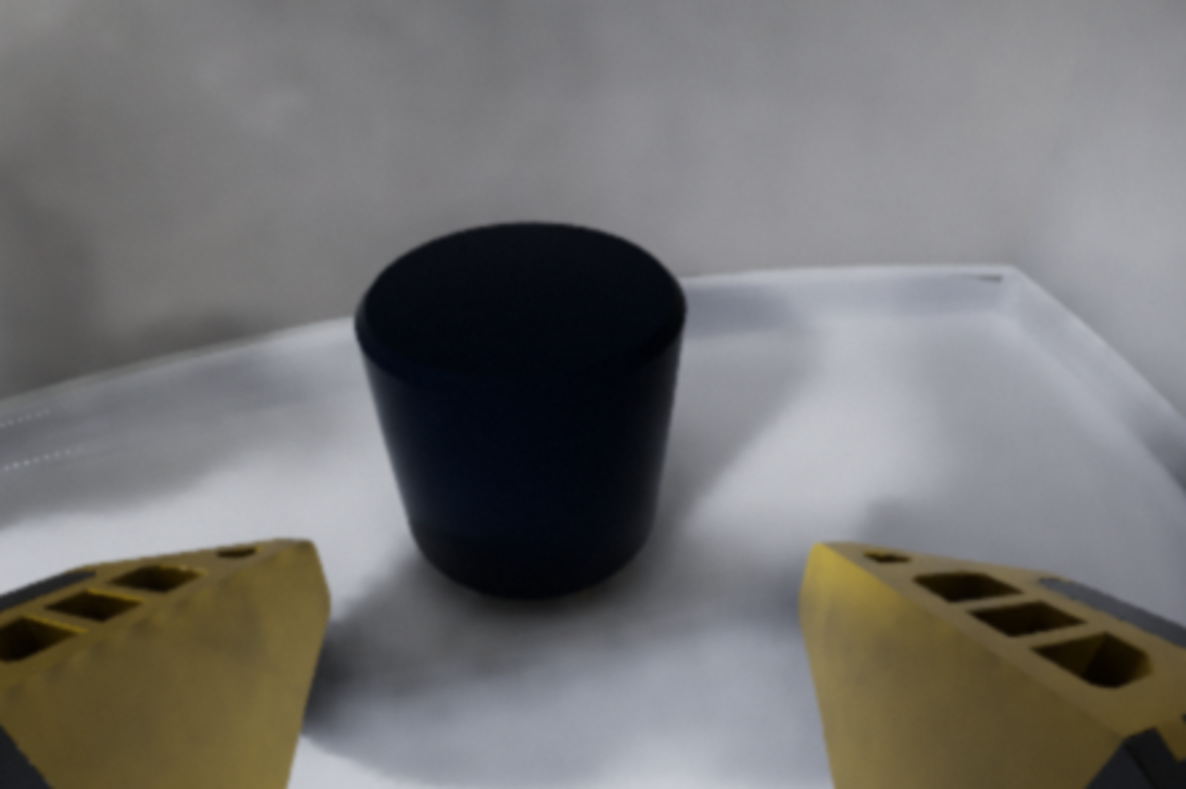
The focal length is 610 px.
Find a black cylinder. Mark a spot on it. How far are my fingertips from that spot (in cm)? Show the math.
Where the fingertips would meet: at (558, 579), depth ≈ 9.0 cm
Black cylinder: at (523, 350), depth ≈ 7.8 cm
Ahead = object depth - fingertip depth = 7.8 - 9.0 = -1.2 cm
Right of the fingertips ≈ -0.4 cm
Down from the fingertips ≈ -3.3 cm
Distance = √(ahead² + right² + down²) = √((-1.2)² + (-0.4)² + (-3.3)²) = 3.5 cm
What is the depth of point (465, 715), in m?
0.10
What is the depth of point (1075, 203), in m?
0.17
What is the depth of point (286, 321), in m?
0.15
